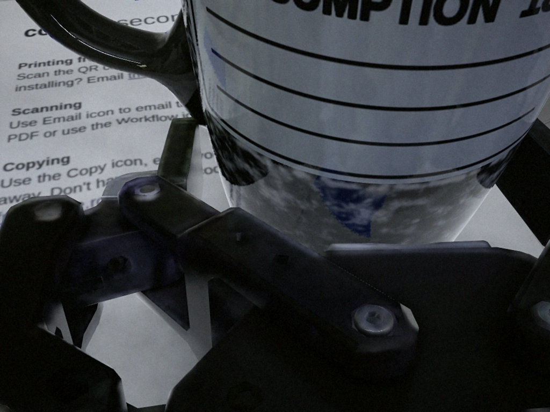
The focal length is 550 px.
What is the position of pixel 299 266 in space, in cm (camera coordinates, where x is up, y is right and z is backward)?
(-0.9, 0.4, -8.4)

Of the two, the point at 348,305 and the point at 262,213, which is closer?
the point at 348,305

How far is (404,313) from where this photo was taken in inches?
2.98

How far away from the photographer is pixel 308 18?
0.083m

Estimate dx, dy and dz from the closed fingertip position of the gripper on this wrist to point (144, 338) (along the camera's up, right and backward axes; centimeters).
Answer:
(-6.7, -6.1, -0.1)

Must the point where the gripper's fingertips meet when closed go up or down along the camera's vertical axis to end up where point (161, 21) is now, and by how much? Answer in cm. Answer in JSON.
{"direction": "up", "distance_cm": 7.3}

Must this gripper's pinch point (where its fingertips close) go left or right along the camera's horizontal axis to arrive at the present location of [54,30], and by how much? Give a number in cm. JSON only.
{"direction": "left", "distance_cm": 7.5}

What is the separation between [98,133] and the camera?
231mm

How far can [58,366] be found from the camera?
7.4cm

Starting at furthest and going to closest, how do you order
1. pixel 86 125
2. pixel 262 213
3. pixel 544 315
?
1. pixel 86 125
2. pixel 262 213
3. pixel 544 315

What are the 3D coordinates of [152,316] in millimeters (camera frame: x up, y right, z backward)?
(-36, -39, -175)

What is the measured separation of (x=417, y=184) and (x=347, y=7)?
4.2 cm

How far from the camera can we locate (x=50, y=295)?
0.088 meters

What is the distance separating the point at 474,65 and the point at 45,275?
77mm

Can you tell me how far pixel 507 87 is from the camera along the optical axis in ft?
0.305

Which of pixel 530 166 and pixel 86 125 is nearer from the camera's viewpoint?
pixel 530 166

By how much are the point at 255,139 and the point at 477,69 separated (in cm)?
4.4

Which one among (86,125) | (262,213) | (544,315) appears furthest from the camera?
(86,125)

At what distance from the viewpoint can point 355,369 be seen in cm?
7.3

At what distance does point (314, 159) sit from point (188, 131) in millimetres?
47

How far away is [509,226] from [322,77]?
0.140 meters

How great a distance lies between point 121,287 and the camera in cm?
11.3

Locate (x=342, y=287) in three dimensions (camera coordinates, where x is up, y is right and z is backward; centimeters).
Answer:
(-1.2, 1.0, -8.0)

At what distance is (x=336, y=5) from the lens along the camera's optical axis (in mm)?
80

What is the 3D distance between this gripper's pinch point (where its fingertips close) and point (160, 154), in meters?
0.087

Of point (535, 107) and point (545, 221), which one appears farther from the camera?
point (545, 221)

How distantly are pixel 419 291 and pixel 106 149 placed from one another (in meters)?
0.167
